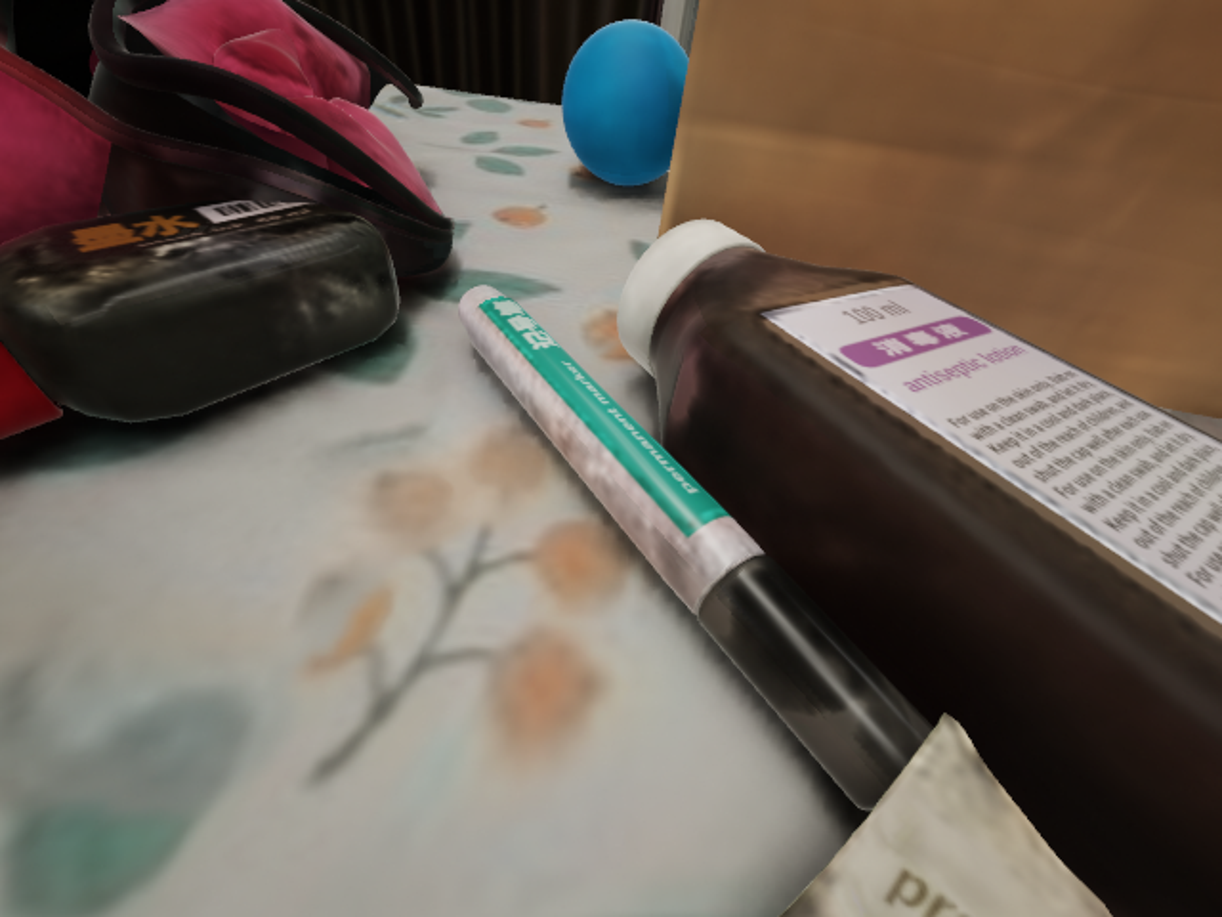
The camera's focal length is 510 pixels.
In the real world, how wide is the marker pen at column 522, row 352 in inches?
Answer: 0.6
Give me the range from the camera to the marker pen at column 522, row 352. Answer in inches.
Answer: 4.5
